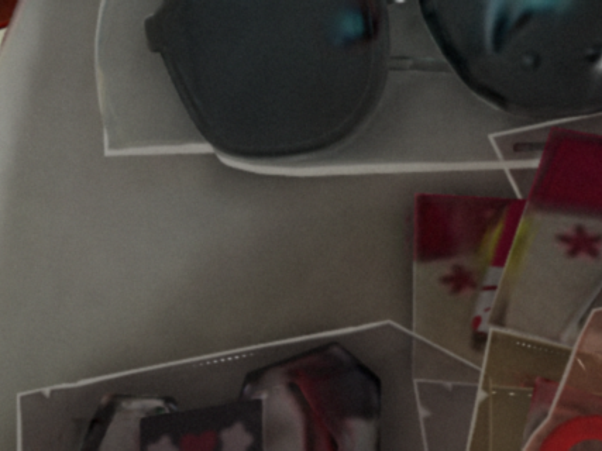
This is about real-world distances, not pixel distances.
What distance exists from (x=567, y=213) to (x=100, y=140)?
4.73 inches

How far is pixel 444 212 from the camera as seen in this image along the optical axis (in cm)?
40.7

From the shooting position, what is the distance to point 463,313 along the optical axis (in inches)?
16.04

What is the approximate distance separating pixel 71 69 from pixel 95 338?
6.2 centimetres

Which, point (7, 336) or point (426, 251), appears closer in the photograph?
point (426, 251)

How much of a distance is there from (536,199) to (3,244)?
0.135m

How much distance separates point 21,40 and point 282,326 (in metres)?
0.092

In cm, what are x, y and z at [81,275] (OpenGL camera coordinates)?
(-5.0, -1.1, -43.7)

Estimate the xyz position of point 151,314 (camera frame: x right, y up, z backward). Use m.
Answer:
(-0.034, -0.020, -0.432)

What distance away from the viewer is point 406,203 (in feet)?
1.376

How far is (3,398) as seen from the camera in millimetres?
439

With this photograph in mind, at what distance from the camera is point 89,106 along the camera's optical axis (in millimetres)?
440

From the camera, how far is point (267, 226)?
0.427 metres

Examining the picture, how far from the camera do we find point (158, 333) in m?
0.431

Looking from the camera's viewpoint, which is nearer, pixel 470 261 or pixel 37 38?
pixel 470 261

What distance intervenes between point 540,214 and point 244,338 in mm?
85

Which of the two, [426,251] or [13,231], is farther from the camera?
[13,231]

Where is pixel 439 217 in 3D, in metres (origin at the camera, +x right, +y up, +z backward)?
(0.029, 0.002, -0.408)

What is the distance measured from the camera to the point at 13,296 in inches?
17.34

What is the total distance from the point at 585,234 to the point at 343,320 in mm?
71

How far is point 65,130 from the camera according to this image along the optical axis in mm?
441
